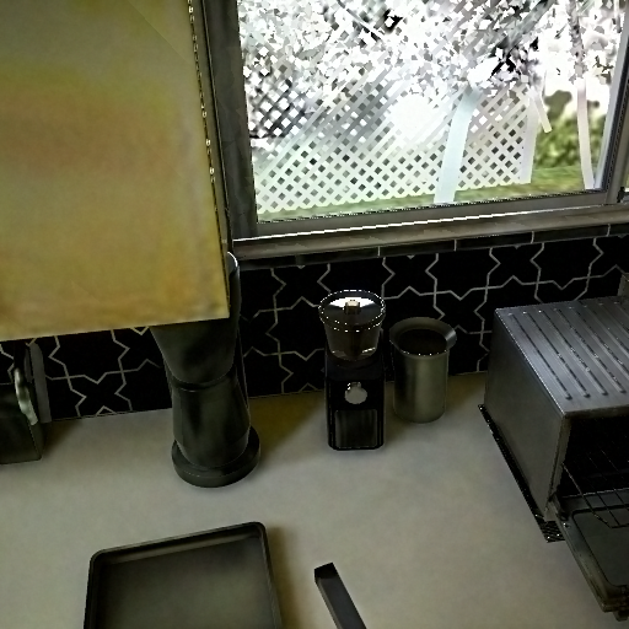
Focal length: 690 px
The scene depth at the coffee grinder at pixel 358,356 is 4.1 feet.
From where the picture was taken, the metal container at pixel 420,385 is about 4.4 feet away.
The picture puts the spot at 335,383 at a depth of 4.1 feet.
The spot at 579,304 lies at roughly 4.1 feet from the camera.
The spot at 62,377 sits 4.6 feet from the camera.
